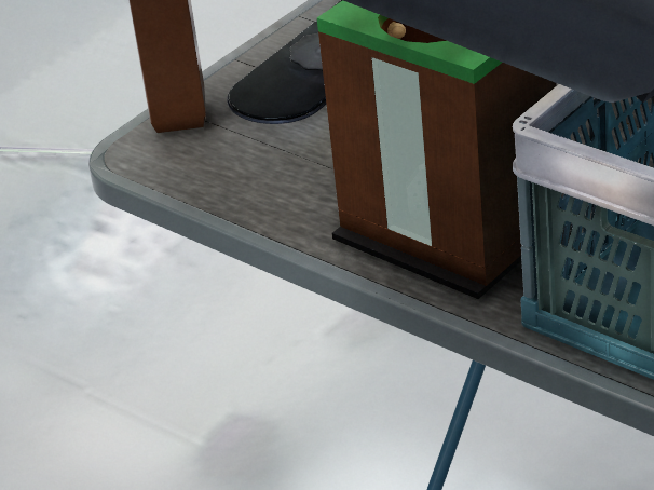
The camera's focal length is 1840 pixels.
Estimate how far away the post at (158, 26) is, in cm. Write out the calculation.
True span ≈ 4.5 cm
Opposite edges: (133, 31), (194, 20)
Span in the image = sqrt((194 - 133)^2 + (31 - 20)^2) = 62 px
Depth = focal length * true span / span in the image = 1840 * 4.5 / 62 = 133.5 cm
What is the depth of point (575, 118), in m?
1.137
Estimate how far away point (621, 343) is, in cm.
112.9
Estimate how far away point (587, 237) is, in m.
1.106
